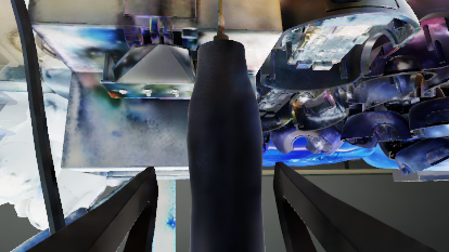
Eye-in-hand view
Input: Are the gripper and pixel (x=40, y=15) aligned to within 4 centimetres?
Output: no
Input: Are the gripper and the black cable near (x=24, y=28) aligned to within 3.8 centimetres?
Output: no
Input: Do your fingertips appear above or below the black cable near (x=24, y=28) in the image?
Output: below
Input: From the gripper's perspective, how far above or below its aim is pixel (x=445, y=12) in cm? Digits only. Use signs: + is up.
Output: +4.8
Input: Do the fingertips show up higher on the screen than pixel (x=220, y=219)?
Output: yes
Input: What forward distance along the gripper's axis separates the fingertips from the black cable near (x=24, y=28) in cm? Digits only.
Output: 2.2
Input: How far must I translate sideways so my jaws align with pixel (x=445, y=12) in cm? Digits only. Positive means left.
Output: -18.6
